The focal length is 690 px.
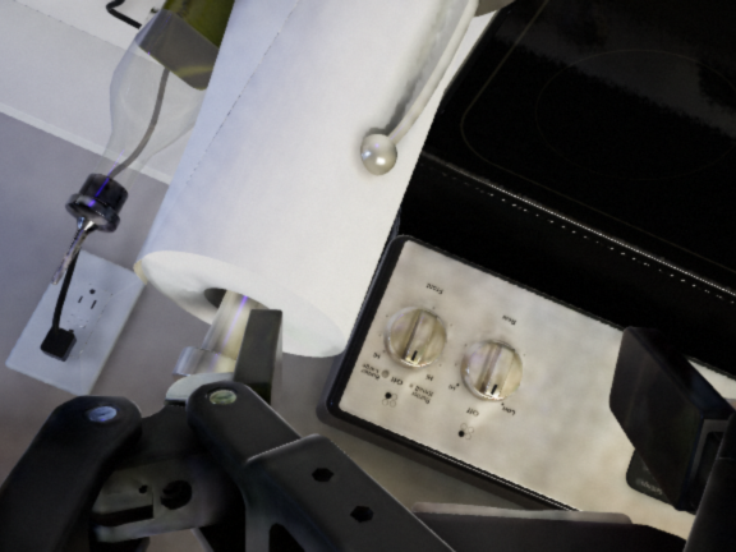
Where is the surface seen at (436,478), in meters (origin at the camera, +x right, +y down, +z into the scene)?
(0.064, 0.192, 0.662)

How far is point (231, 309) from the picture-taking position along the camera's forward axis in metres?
0.31

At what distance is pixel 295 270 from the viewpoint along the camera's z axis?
28.3cm

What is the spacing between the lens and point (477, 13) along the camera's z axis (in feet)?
1.60

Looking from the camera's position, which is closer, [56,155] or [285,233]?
[285,233]

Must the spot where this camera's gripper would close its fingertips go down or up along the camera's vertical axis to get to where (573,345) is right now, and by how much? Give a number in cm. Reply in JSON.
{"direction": "down", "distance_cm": 4.4}

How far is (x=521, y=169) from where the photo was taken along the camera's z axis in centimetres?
65.5

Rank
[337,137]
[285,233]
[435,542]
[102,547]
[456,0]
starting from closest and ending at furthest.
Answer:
[435,542] < [102,547] < [285,233] < [337,137] < [456,0]

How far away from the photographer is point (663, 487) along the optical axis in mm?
139

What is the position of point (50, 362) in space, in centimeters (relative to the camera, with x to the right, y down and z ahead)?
(-28.1, 7.6, 59.5)

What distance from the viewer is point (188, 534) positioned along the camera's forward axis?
1.925 feet

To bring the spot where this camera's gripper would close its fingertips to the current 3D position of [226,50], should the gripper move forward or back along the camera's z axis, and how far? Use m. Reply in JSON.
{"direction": "forward", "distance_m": 0.197}

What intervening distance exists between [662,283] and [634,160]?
164 mm

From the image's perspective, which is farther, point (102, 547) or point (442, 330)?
point (442, 330)

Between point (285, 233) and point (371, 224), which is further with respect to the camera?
point (371, 224)

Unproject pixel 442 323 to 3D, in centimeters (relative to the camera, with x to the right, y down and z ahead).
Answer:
(6.1, 3.9, 57.1)

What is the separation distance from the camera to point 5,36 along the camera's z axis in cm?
65.8

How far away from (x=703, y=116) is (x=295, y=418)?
1.375 ft

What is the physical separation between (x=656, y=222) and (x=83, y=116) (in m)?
0.55

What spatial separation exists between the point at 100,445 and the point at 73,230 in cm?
60.0

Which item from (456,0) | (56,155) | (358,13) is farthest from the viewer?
(56,155)

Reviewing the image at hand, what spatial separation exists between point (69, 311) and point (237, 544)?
21.93 inches

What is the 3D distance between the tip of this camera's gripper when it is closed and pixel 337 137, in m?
0.16

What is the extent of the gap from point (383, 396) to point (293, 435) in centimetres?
47.1

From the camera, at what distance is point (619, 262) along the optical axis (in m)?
0.70

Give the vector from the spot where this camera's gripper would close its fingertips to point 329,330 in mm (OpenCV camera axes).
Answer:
(-36, 10, 138)

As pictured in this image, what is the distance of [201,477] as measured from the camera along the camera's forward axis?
0.363ft
